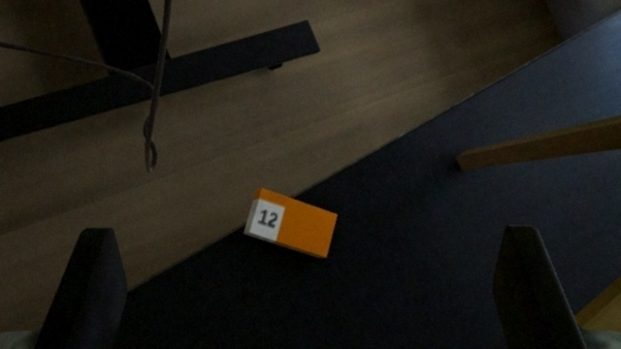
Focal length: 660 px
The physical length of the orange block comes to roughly 0.10 metres.
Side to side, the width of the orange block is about 0.05 metres.
